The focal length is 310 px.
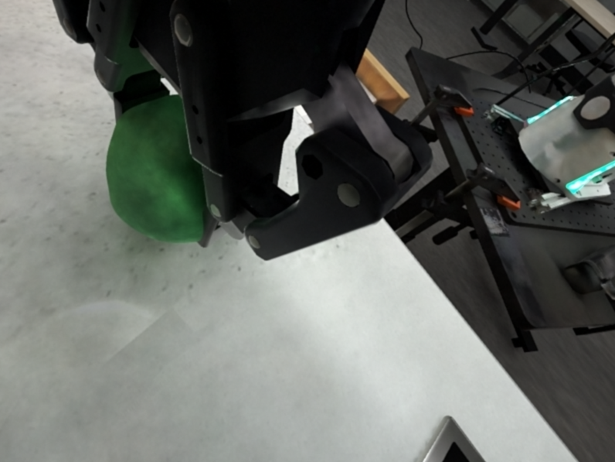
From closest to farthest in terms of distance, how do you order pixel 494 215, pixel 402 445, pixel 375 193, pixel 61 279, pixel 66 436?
1. pixel 375 193
2. pixel 66 436
3. pixel 61 279
4. pixel 402 445
5. pixel 494 215

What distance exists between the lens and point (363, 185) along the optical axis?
0.06 metres

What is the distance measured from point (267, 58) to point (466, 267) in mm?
1749

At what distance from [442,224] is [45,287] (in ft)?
5.72

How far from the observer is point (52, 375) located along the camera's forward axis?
13.5 centimetres

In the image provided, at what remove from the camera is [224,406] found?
0.515 feet

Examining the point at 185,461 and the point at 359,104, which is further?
the point at 185,461

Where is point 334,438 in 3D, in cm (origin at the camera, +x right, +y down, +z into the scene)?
(1.4, 10.8, 17.2)

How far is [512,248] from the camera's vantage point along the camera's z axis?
1.628ft

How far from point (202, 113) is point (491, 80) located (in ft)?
3.04

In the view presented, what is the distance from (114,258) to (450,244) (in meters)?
1.69

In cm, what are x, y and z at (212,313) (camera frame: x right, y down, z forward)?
(-5.2, 4.4, 17.3)

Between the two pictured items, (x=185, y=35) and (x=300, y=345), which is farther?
(x=300, y=345)

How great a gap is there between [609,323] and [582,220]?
7.71 inches

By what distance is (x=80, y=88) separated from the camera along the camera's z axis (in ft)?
0.65

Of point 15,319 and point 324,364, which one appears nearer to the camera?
point 15,319

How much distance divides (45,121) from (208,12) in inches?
7.13

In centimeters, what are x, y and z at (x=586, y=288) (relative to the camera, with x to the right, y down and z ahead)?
(42.2, 8.5, 49.4)

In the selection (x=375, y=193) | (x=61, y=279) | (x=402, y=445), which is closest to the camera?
(x=375, y=193)

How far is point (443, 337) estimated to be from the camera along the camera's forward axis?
9.07 inches

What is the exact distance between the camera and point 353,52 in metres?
0.07

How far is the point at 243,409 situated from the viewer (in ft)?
0.53

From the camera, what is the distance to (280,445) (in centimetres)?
16.0
